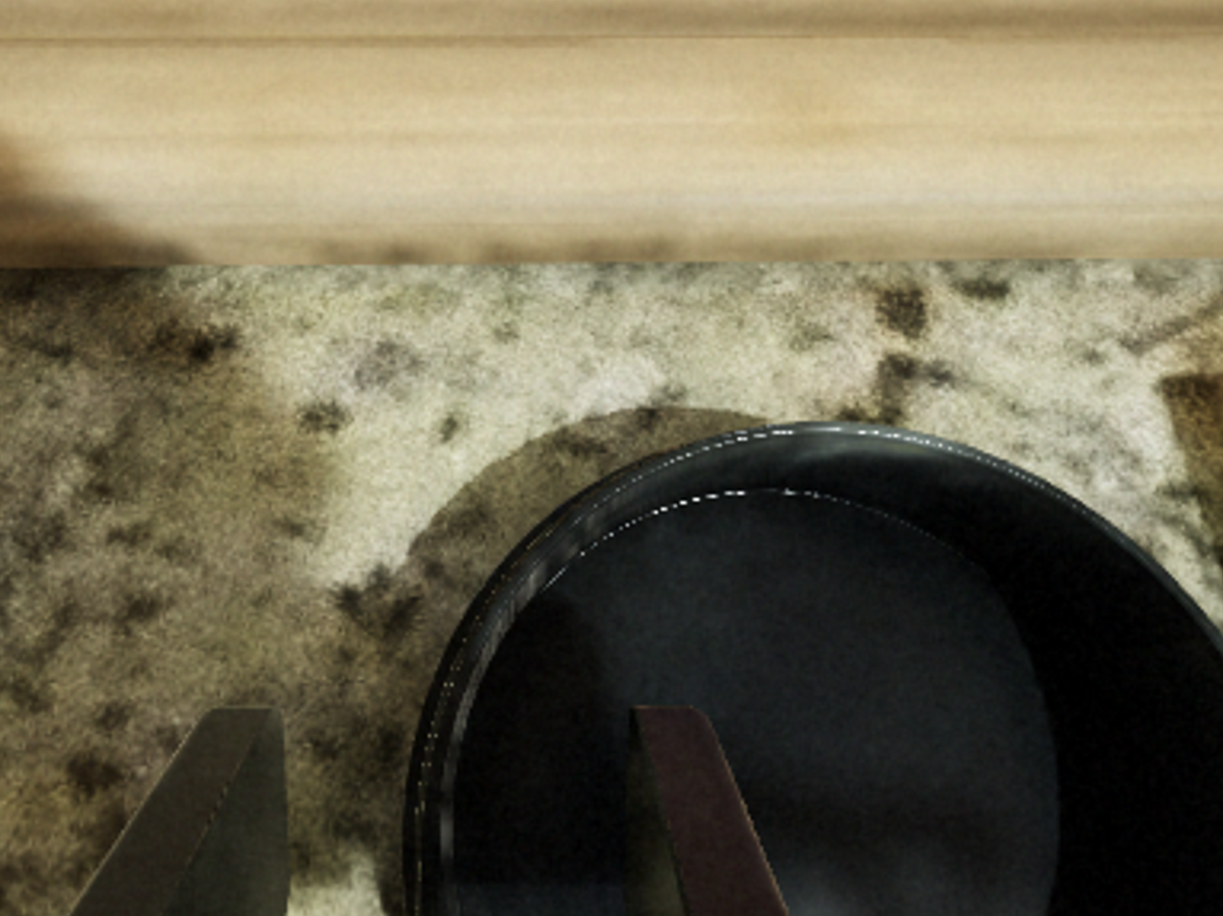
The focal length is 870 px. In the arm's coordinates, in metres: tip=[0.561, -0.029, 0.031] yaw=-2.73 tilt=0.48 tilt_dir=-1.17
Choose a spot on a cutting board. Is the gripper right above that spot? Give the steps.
Cutting board: at (298, 196)
Going straight down, the gripper lands at: (469, 778)
Offset right in the image ≈ -0.024 m
Offset up in the image ≈ 0.077 m
Image right, in the arm's axes = (cos(yaw), sin(yaw)) = (cos(-2.73), sin(-2.73)) = (-0.916, -0.400)
Image up, in the arm's axes = (-sin(yaw), cos(yaw)) = (0.400, -0.916)
Move = offset right × image right + offset up × image up = -0.024 × (-0.916, -0.400) + 0.077 × (0.400, -0.916) = (0.053, -0.061) m
Target = tip + move = (0.561, -0.029) + (0.053, -0.061) = (0.614, -0.090) m
Length of the move = √(0.053² + (-0.061)²) = 0.081 m
Lined up (within 0.02 m)? 0.081 ≥ 0.02, so no
